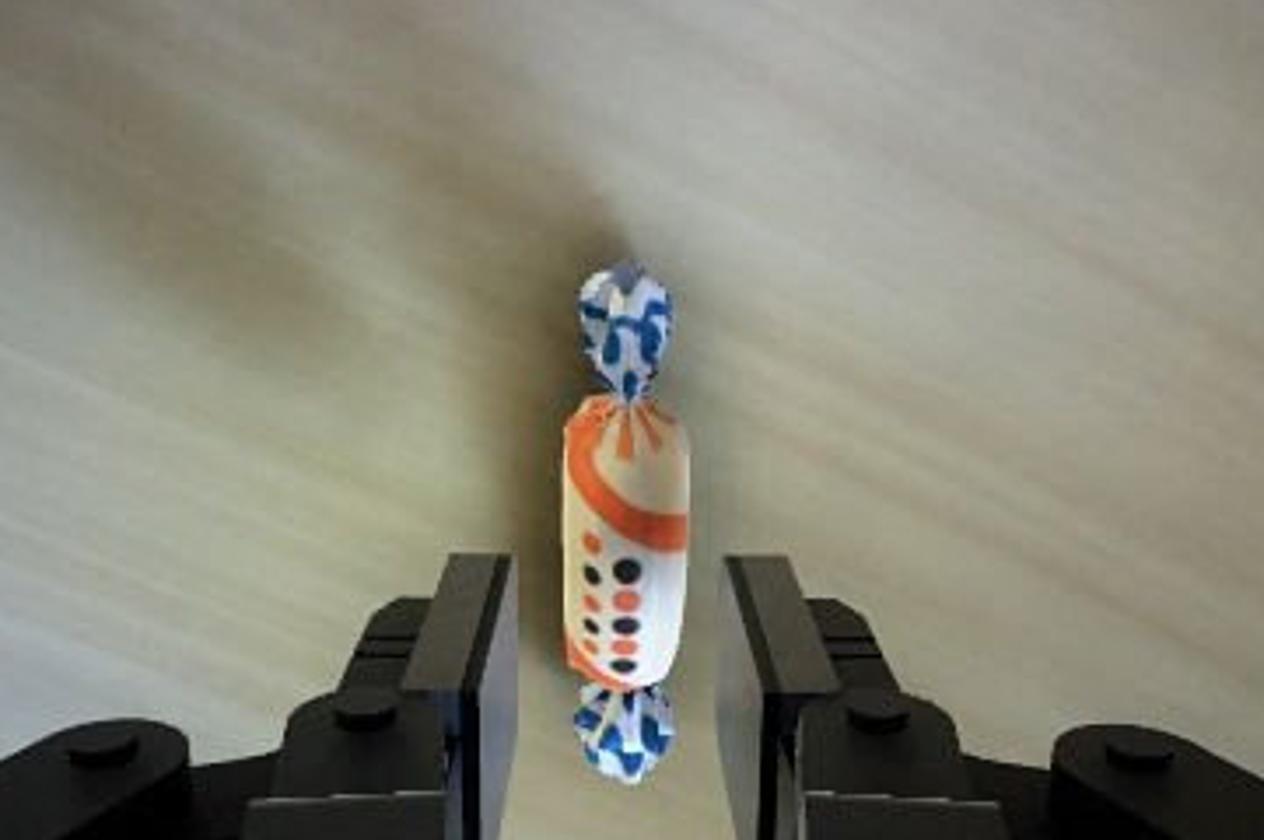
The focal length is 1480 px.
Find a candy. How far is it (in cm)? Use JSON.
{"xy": [617, 316], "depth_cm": 15.2}
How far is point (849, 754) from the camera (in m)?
0.109
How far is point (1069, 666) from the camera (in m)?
0.196
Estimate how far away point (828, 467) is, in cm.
17.7
